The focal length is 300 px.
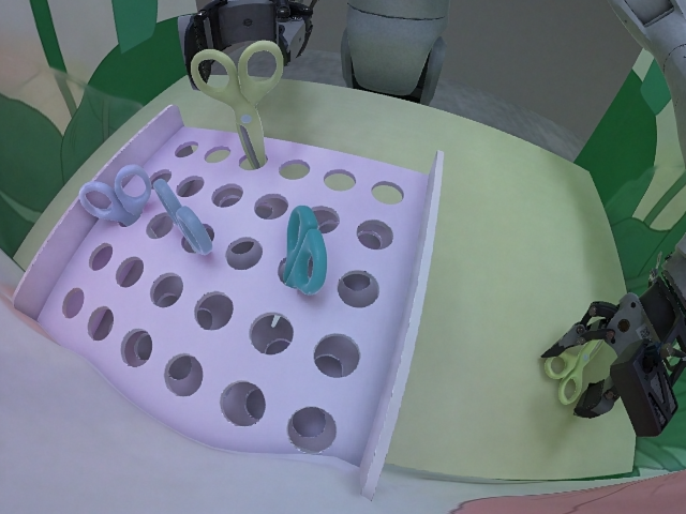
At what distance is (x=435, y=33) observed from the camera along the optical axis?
17.90 inches

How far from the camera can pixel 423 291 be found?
0.477 ft

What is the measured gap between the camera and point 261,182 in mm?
224

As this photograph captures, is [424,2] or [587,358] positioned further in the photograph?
[424,2]

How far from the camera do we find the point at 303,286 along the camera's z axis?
0.161 meters

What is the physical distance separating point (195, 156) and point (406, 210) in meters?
0.195

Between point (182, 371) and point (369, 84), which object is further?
point (369, 84)

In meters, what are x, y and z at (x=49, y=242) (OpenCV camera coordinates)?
(-0.228, -0.011, 0.149)

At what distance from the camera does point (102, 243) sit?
18.4 centimetres

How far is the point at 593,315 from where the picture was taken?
210mm

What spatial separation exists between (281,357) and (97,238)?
189 millimetres

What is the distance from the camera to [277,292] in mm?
175

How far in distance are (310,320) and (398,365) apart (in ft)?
0.198

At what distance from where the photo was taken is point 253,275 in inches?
7.07

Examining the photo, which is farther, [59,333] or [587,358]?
[587,358]

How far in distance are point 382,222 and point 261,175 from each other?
0.347 ft

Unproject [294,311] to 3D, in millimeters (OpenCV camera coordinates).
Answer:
(-29, 32, 169)
